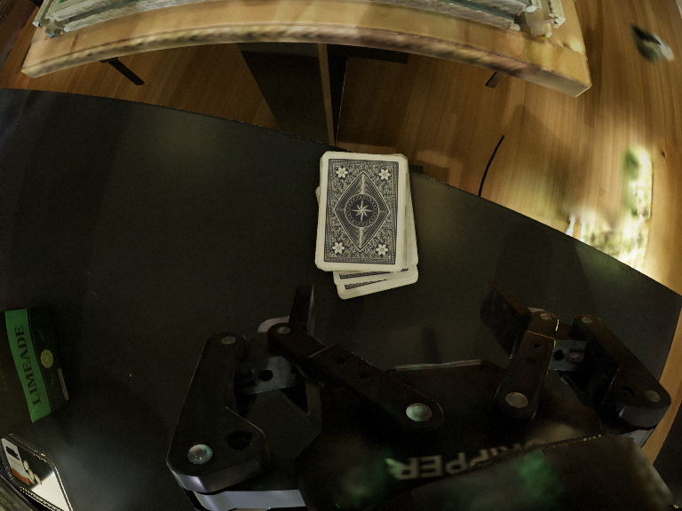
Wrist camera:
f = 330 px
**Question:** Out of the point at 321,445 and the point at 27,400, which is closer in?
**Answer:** the point at 321,445

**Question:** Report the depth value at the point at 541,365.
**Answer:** 3.1 inches

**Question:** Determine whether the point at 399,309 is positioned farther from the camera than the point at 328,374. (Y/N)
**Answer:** Y

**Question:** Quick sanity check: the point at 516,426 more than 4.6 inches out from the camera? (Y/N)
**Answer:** N

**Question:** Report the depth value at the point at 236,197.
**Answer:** 10.2 inches

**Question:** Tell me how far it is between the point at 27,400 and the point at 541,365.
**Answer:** 15.5 inches

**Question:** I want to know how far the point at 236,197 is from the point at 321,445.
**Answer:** 8.9 inches

